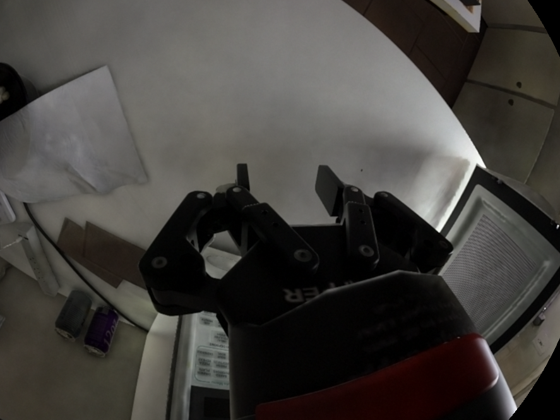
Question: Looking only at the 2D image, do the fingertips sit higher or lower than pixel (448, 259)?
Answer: higher

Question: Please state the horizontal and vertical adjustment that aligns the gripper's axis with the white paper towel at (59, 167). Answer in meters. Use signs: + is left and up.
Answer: [0.301, -0.030]

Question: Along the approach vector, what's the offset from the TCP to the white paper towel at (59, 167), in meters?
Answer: 0.119

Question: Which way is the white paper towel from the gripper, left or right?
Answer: left

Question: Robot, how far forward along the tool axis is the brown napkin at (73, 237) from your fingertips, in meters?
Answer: 0.140

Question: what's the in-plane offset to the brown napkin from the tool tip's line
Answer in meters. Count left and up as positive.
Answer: [0.352, -0.182]

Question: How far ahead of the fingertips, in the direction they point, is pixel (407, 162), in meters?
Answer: 0.145

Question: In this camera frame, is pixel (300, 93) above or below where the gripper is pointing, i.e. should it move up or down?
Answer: up

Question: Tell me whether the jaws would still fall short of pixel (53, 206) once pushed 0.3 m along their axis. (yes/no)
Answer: no

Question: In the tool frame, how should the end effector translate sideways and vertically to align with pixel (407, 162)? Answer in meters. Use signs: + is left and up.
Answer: [-0.252, -0.044]

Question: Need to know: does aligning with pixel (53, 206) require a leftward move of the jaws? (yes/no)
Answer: yes

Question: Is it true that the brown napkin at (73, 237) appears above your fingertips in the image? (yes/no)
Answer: no

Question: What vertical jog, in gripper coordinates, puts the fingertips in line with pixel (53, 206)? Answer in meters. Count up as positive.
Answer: -0.115

